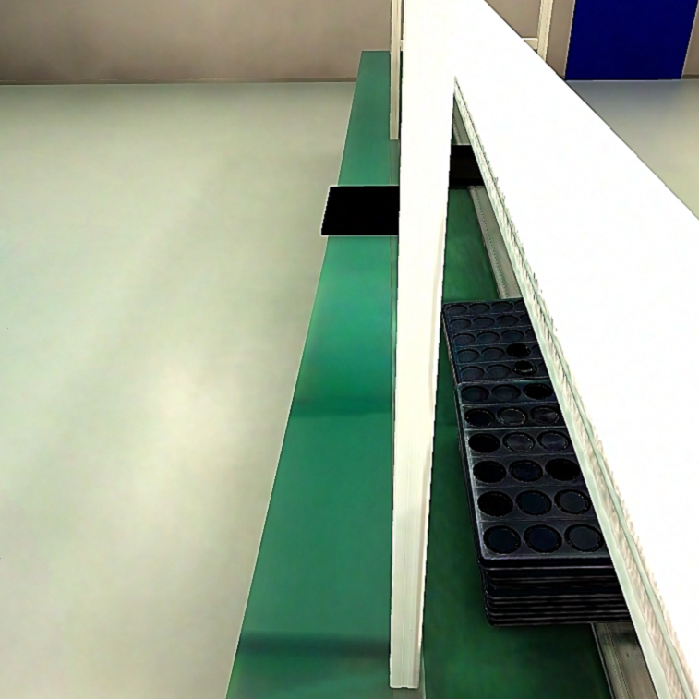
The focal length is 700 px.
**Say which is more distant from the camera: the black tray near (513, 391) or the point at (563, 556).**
The black tray near (513, 391)

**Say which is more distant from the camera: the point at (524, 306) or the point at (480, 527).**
The point at (524, 306)

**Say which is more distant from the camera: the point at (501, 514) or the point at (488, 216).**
The point at (488, 216)

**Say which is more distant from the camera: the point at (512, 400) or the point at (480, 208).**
The point at (480, 208)

